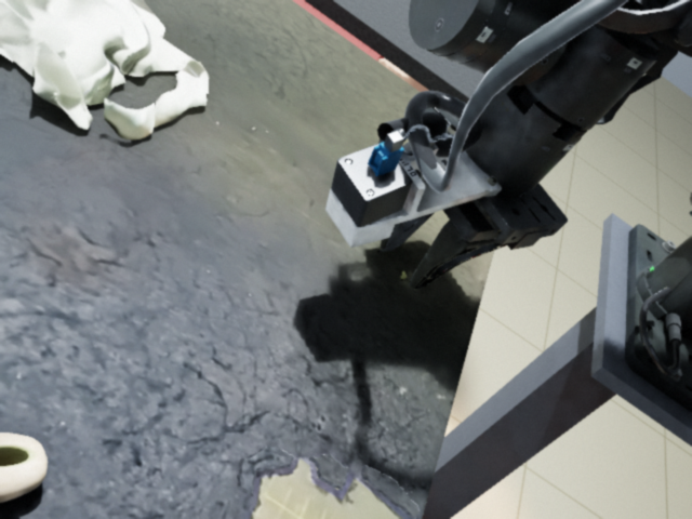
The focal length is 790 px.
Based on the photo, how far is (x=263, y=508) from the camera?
1.216 feet

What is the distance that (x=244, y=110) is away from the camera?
57.3 centimetres

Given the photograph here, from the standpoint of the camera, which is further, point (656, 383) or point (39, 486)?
point (656, 383)

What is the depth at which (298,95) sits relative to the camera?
62.5cm

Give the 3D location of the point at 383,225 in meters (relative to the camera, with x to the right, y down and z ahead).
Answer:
(0.020, -0.018, 0.420)

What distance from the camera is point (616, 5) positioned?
294 millimetres

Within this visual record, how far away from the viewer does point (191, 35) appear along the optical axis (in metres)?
0.603

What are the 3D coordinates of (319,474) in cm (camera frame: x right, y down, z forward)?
(-1.3, 10.8, 39.8)

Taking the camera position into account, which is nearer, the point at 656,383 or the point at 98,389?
the point at 98,389

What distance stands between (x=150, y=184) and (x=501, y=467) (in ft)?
1.542

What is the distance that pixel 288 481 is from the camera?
1.270 feet

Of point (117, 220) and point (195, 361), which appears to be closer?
point (195, 361)

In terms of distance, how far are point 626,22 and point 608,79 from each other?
4.5 cm

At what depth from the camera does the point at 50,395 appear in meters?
0.353

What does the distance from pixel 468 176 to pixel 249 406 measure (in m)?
0.171

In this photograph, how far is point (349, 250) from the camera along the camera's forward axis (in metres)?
0.530
